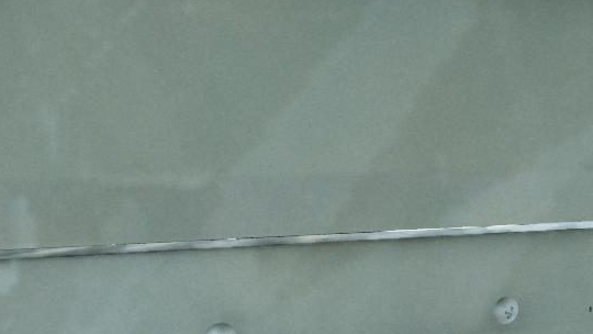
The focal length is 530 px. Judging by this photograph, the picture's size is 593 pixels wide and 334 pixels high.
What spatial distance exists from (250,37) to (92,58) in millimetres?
39

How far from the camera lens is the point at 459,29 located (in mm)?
154

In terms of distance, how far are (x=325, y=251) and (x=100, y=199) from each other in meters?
0.064

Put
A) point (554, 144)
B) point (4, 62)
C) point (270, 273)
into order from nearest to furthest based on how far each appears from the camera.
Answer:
point (4, 62) < point (270, 273) < point (554, 144)

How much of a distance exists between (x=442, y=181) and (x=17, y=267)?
4.65 inches

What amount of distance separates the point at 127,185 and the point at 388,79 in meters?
0.076

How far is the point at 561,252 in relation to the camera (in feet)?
0.588

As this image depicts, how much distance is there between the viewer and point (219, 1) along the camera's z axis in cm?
13.2

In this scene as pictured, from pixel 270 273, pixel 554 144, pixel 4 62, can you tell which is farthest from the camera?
pixel 554 144

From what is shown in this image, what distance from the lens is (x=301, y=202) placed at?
5.71 inches

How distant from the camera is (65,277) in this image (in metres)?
0.131

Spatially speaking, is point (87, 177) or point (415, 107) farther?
point (415, 107)

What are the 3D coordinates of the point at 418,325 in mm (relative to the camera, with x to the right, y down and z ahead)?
(38, 50, 166)

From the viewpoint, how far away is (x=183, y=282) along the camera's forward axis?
0.141m

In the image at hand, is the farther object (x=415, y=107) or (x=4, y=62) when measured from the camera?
(x=415, y=107)

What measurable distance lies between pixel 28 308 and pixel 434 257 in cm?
11.6

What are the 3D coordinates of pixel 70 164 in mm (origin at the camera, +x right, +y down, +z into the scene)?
(-55, -1, 126)

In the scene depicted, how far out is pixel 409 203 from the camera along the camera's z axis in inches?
6.12

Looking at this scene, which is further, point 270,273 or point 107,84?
point 270,273

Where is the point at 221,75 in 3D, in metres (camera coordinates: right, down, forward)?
(-0.019, -0.023, 0.135)

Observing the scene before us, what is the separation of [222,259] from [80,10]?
72 millimetres

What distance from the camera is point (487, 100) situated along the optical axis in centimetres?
15.9

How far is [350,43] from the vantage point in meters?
0.144
